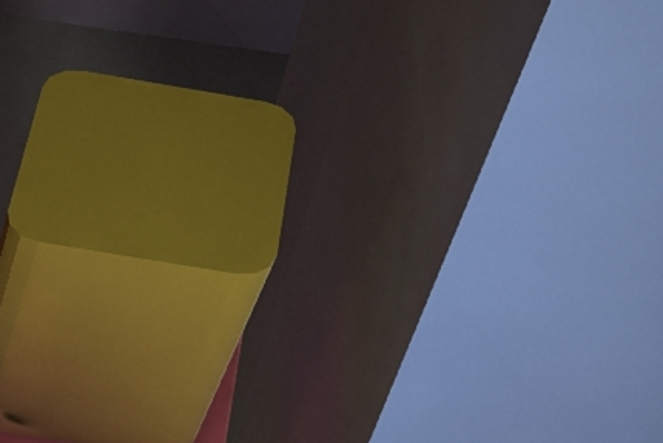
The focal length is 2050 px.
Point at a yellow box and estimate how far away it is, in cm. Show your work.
Position in the image: (182, 223)
Edge pixels: (1, 232), (255, 301)
Span in pixels = √((255 - 1)² + (301 - 232)²) = 263 px
Real span ≈ 15.1 cm
Depth = focal length × real span / span in pixels = 2050 × 15.1 / 263 = 117.7 cm
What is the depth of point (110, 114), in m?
1.217
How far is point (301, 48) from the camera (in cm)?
164.1
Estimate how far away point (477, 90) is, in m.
1.089
